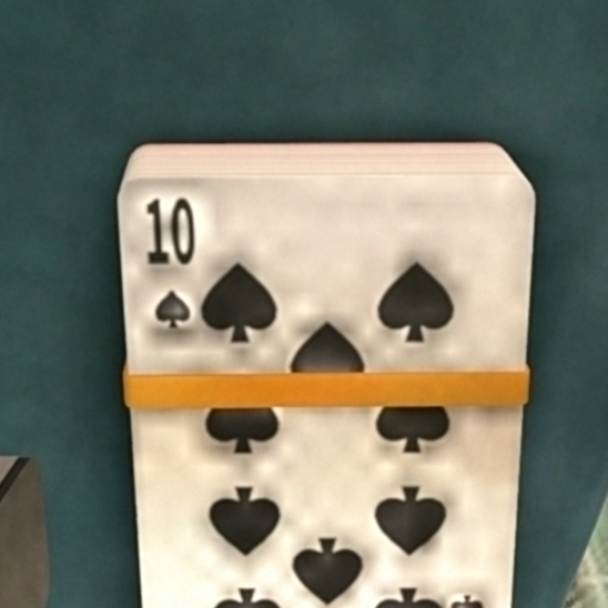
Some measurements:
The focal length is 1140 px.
Range to the surface at <472, 112> in m?
0.172 metres

From the camera, how far is the surface at <264, 267> in m?
0.160 metres

Guess how far the surface at <0, 194> is from the lens. Measure in m.
0.176 metres

